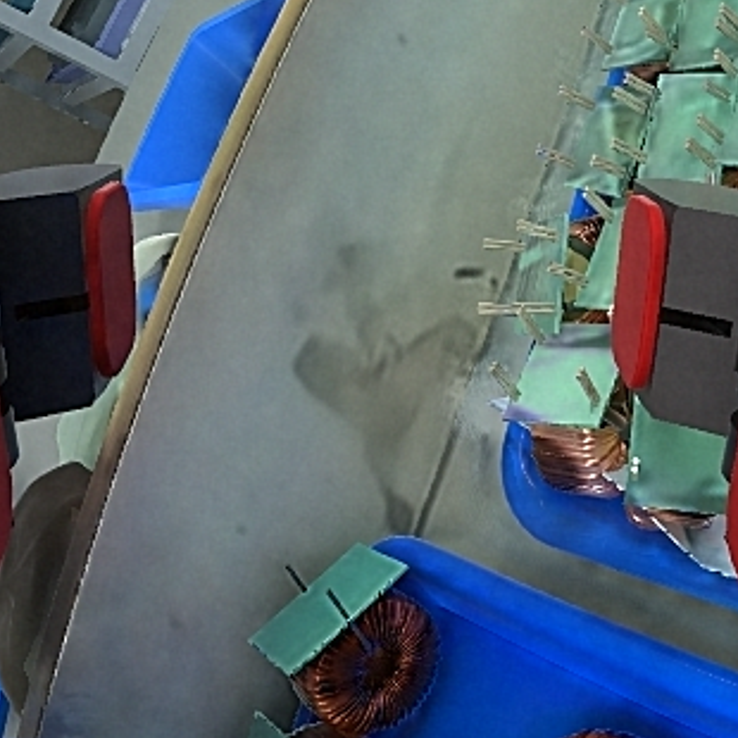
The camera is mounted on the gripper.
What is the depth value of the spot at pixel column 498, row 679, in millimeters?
244mm
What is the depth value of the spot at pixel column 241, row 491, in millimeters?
252mm
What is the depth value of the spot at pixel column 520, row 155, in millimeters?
297mm
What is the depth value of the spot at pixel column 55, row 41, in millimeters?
1493mm
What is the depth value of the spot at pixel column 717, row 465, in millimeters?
177mm
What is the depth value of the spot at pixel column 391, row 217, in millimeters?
268mm
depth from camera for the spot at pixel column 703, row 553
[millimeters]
180mm
